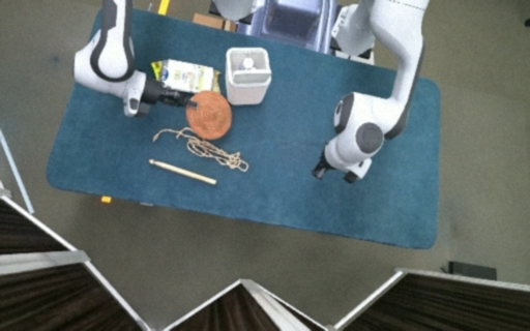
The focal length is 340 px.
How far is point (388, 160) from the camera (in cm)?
130.7
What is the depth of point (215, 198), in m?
1.168
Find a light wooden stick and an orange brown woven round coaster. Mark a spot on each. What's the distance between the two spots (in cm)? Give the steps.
Light wooden stick: pixel (213, 182), depth ≈ 116.3 cm
Orange brown woven round coaster: pixel (213, 122), depth ≈ 110.8 cm
Gap across the image ≈ 19.9 cm
Depth gap = 116.3 − 110.8 = 5.5 cm
Straight-line distance = √(gap across the image² + depth gap²) = √(19.9² + 5.5²) = 20.6 cm
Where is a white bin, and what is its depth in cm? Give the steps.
Location: (254, 85)
Edges: (248, 47), (248, 104)
Size in pixels = 104 − 47 = 57 px
True size ≈ 19.9 cm
Distance from the camera = focal length × true size ÷ size in pixels = 340 × 19.9 ÷ 57 = 118.7 cm
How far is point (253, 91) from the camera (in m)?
1.146
